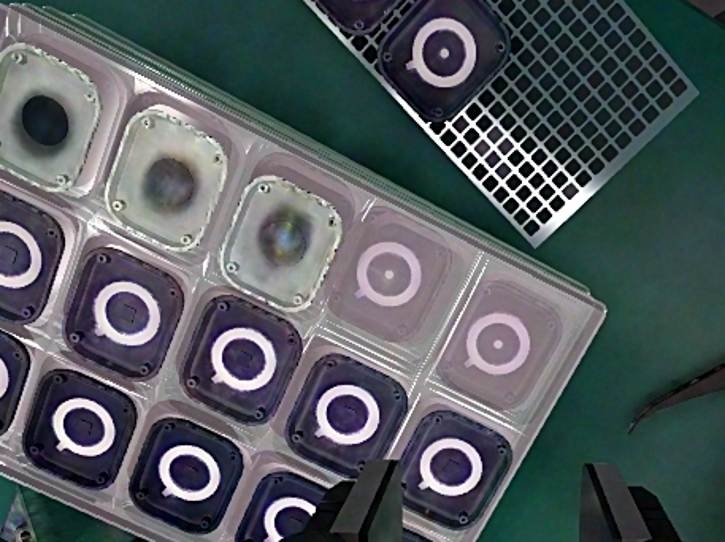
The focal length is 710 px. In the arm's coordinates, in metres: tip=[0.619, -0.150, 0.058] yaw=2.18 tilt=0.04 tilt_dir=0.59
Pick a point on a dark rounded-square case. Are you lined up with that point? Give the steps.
Dark rounded-square case: at (365, 420)
Going straight down, the gripper lands at: (493, 364)
Gap right in the image ≈ -0.048 m
Gap up in the image ≈ -0.021 m
Image right, in the arm's axes = (cos(yaw), sin(yaw)) = (cos(2.18), sin(2.18)) = (-0.572, 0.820)
Image up, in the arm's axes = (-sin(yaw), cos(yaw)) = (-0.820, -0.572)
Move = gap right × image right + gap up × image up = -0.048 × (-0.572, 0.820) + (-0.021) × (-0.820, -0.572) = (0.045, -0.027) m
New position = tip + move = (0.619, -0.150) + (0.045, -0.027) = (0.664, -0.177) m
Length of the move = √(0.045² + (-0.027)²) = 0.052 m
Lined up (within 0.02 m)? 0.052 ≥ 0.02, so no
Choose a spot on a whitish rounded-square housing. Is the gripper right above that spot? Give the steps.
Whitish rounded-square housing: at (40, 135)
Going straight down, the gripper lands at: (493, 364)
Gap right in the image ≈ -0.153 m
Gap up in the image ≈ 0.079 m
Image right, in the arm's axes = (cos(yaw), sin(yaw)) = (cos(2.18), sin(2.18)) = (-0.572, 0.820)
Image up, in the arm's axes = (-sin(yaw), cos(yaw)) = (-0.820, -0.572)
Move = gap right × image right + gap up × image up = -0.153 × (-0.572, 0.820) + 0.079 × (-0.820, -0.572) = (0.023, -0.171) m
New position = tip + move = (0.619, -0.150) + (0.023, -0.171) = (0.642, -0.321) m
Length of the move = √(0.023² + (-0.171)²) = 0.173 m
Lined up (within 0.02 m)? 0.173 ≥ 0.02, so no
